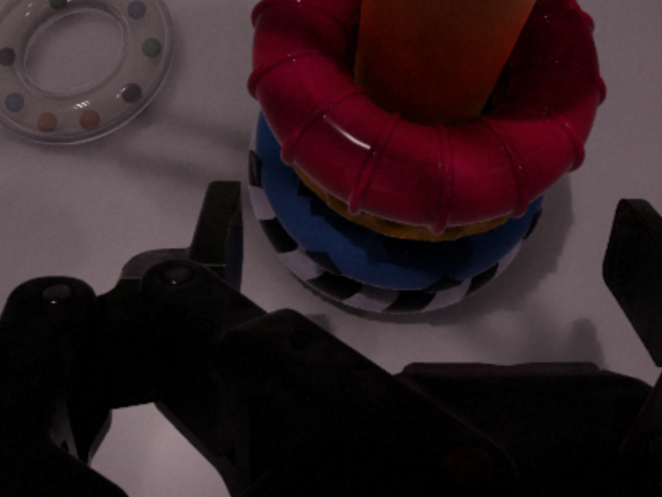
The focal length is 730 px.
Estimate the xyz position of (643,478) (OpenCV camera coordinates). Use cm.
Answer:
(3.5, 2.6, 7.4)

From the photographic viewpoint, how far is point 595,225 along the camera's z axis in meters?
0.270

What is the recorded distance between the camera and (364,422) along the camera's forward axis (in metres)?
0.080

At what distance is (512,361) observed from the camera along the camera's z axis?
0.832 feet

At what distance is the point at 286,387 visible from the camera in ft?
0.282

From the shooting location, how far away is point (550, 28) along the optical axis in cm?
17.6

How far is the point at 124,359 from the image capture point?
0.362ft

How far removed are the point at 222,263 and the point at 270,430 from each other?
33mm

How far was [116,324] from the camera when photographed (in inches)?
4.28

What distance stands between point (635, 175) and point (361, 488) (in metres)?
0.238

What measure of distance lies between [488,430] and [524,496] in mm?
12

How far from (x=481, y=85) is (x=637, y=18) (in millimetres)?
180

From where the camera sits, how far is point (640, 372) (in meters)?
0.254

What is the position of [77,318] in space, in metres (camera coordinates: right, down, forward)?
(-0.037, 0.010, 0.102)
